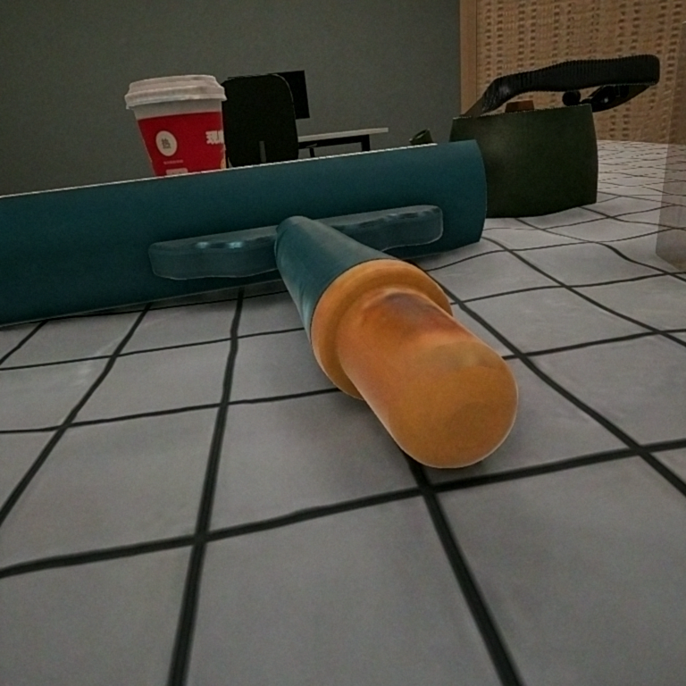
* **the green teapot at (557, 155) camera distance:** 11 inches
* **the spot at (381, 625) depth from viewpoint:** 3 inches
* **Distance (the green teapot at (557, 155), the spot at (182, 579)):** 11 inches
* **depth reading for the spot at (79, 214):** 8 inches
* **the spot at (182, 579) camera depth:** 3 inches
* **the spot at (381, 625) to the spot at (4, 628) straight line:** 2 inches
